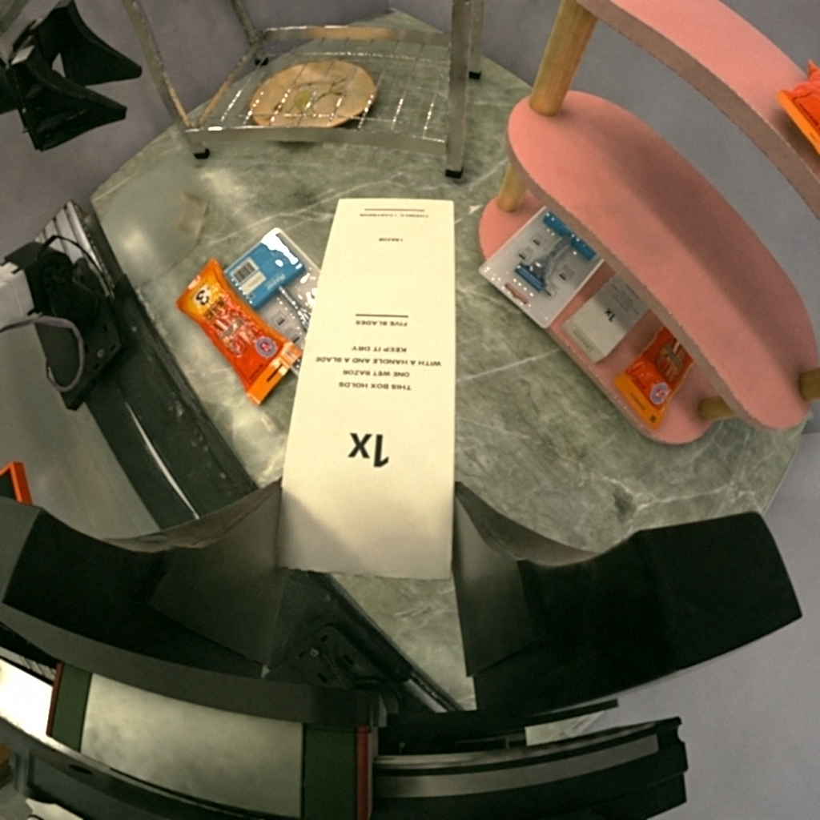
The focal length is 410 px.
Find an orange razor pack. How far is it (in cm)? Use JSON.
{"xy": [639, 378], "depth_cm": 41.3}
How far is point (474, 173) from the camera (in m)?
0.492
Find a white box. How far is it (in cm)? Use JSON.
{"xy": [354, 460], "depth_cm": 12.9}
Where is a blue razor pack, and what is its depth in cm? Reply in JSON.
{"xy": [536, 275], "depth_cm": 42.3}
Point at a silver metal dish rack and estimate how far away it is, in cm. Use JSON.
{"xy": [460, 43], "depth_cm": 29.0}
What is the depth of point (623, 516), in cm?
43.2
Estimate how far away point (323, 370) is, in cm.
14.2
